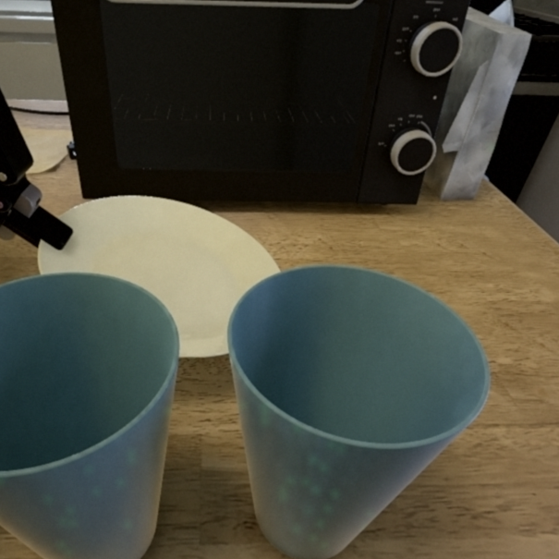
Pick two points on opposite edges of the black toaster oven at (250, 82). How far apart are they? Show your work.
True size ≈ 35.6 cm
Edges: (62, 79), (447, 86)
Apparent size = √((447 − 62)² + (86 − 79)²) = 385 px
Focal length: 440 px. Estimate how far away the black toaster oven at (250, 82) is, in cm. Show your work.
Depth = focal length × true size / apparent size = 440 × 35.6 / 385 = 40.7 cm
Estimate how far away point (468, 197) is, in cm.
52.4
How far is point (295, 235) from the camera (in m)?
0.452
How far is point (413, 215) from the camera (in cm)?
49.3
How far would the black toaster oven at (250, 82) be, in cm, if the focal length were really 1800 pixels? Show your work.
Depth = focal length × true size / apparent size = 1800 × 35.6 / 385 = 166.4 cm
